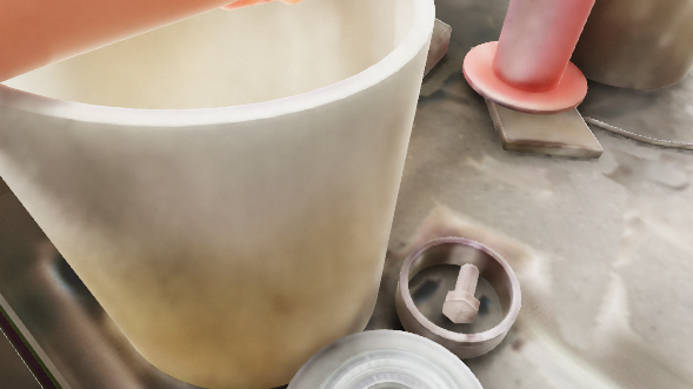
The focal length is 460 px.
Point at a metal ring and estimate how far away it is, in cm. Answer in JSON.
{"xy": [439, 253], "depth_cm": 14.2}
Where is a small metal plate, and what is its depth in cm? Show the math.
Location: (521, 138)
Opposite edges: (494, 124), (594, 135)
Span in pixels = √((594 - 494)² + (135 - 124)²) = 101 px
Physical span ≈ 4.0 cm
Depth = focal length × physical span / span in pixels = 460 × 4.0 / 101 = 18.2 cm
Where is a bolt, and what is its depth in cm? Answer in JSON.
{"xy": [458, 312], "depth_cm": 13.1}
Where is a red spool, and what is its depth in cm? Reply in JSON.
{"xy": [526, 46], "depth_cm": 18.4}
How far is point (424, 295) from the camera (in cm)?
14.0
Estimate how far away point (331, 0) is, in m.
0.102
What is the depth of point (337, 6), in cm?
10.2
